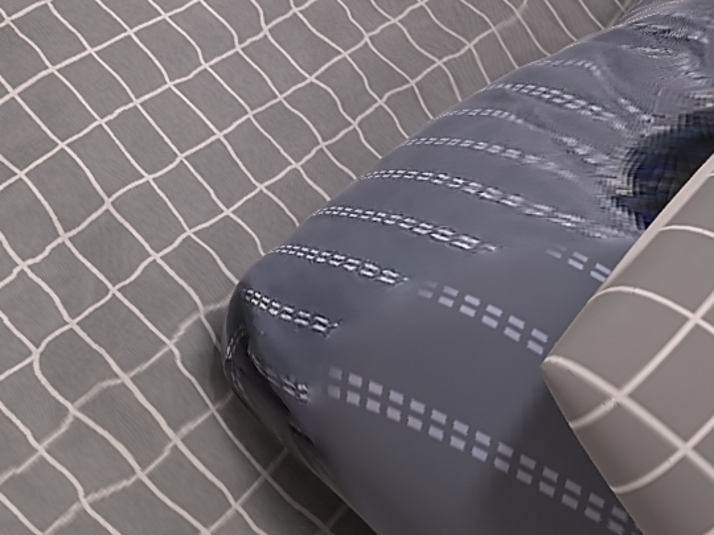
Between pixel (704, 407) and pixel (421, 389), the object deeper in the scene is pixel (421, 389).
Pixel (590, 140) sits 0.758 meters from the camera.
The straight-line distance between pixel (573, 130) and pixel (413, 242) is 0.132 meters.
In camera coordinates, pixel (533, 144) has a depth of 0.753 meters.
